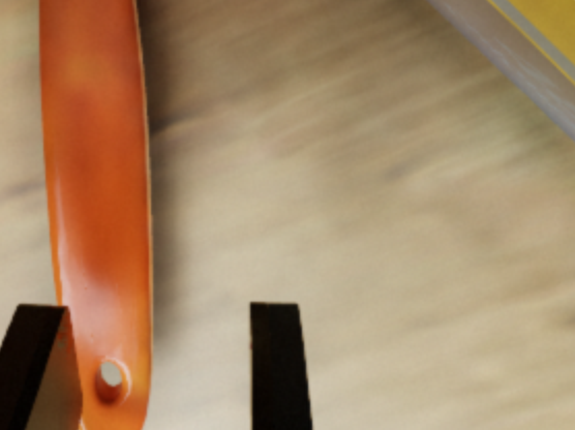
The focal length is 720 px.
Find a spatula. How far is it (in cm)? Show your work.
Location: (92, 249)
Endpoints: (41, 119), (146, 113)
Apparent span = sqrt((146 - 41)^2 + (119 - 113)^2) = 105 px
True span: about 1.7 cm
Distance = focal length * true span / apparent span = 720 * 1.7 / 105 = 11.7 cm
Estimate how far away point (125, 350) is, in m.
0.129
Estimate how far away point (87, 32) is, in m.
0.113
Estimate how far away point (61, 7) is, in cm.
11.2
